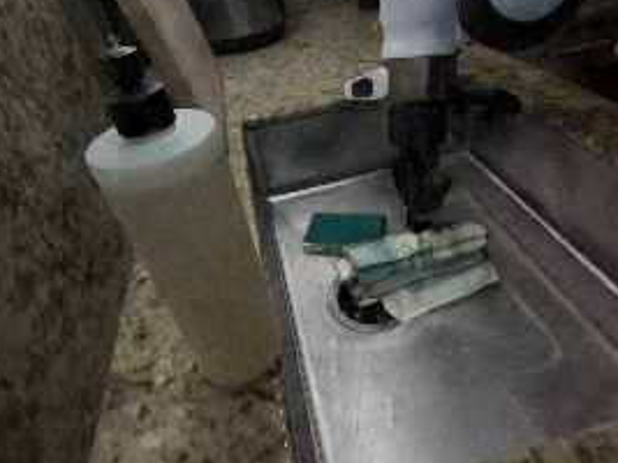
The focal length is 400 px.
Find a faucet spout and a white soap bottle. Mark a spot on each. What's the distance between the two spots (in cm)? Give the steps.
Faucet spout: at (84, 3), depth ~ 26.6 cm
White soap bottle: at (209, 285), depth ~ 21.4 cm
Offset across the image ~ 20.0 cm
Depth offset = 26.6 - 21.4 = 5.2 cm
Distance = sqrt(offset across the image**2 + depth offset**2) = sqrt(20.0**2 + 5.2**2) = 20.7 cm
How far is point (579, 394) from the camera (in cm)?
39.3
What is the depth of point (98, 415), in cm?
26.8
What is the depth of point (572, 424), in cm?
37.2
